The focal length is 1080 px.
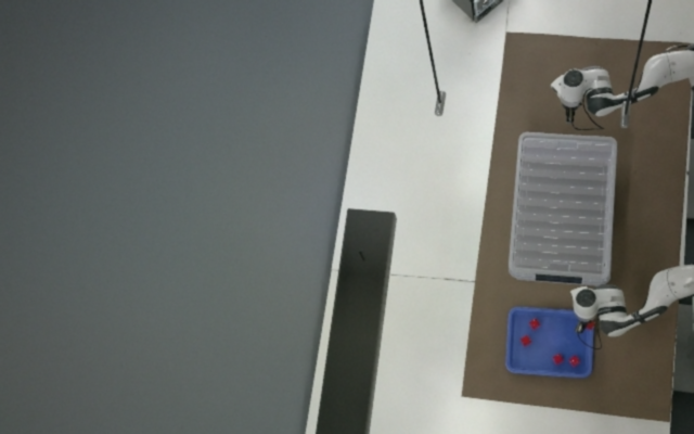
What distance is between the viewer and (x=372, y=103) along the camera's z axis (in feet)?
15.56

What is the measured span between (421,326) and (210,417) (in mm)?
1335

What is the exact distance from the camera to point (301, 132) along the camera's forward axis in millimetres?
5573

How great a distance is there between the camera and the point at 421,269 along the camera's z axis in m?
4.48

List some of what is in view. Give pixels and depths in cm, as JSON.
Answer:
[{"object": "clear box lid", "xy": [576, 219], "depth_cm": 426.9}, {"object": "clear plastic box", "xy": [570, 280], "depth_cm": 419.0}]

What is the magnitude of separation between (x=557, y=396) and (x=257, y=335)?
163.8 centimetres

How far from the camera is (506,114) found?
4.63 m

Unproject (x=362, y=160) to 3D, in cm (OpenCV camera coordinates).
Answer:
(6.8, -24.5, 467.1)

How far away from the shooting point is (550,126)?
4.58 meters

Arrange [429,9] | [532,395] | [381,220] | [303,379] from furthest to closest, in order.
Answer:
[303,379]
[429,9]
[532,395]
[381,220]

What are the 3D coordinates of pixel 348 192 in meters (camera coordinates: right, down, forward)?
(0.007, -0.104, 4.636)

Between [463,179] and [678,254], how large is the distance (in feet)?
3.02

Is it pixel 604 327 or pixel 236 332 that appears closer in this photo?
pixel 604 327

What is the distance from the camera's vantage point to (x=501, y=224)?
4.48 m

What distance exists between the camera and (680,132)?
4.48 metres

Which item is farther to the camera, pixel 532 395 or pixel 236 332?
pixel 236 332

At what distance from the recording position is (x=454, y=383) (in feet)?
14.21

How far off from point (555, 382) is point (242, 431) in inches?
64.27
